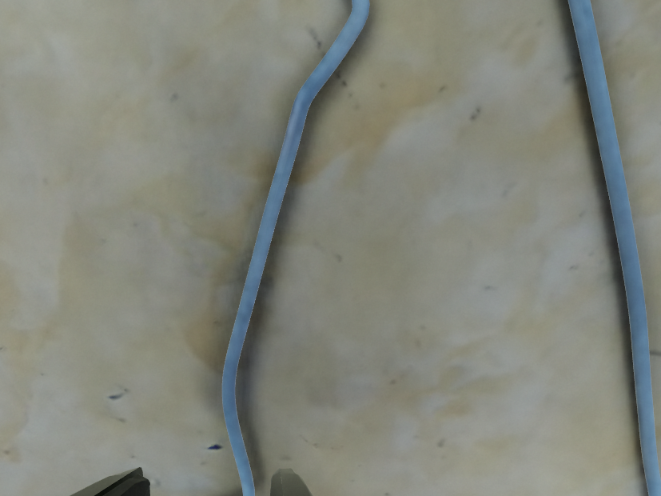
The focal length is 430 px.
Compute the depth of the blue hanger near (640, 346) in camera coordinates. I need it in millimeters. ~129 mm
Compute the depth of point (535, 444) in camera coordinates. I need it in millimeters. ~148 mm
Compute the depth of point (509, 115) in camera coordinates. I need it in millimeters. ~104 mm
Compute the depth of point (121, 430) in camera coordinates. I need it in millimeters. ~134 mm
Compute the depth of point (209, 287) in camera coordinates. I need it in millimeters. ~116 mm
